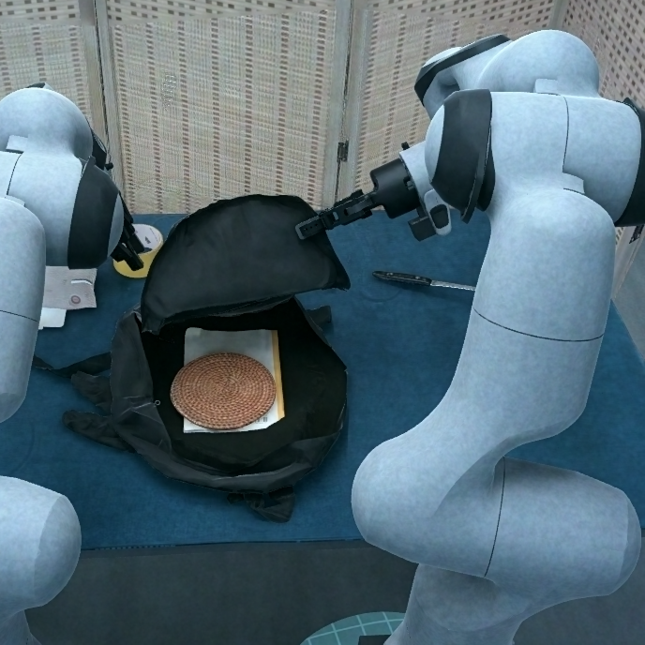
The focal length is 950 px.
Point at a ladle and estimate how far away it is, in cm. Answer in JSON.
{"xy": [397, 277], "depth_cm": 160.7}
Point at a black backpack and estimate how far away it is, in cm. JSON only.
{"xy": [248, 250], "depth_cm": 132.7}
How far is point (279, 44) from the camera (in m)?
1.621
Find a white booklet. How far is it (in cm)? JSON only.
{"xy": [217, 342], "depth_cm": 147.8}
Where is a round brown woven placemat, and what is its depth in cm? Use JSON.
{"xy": [199, 392], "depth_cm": 138.8}
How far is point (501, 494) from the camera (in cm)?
81.4
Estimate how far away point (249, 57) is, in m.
1.659
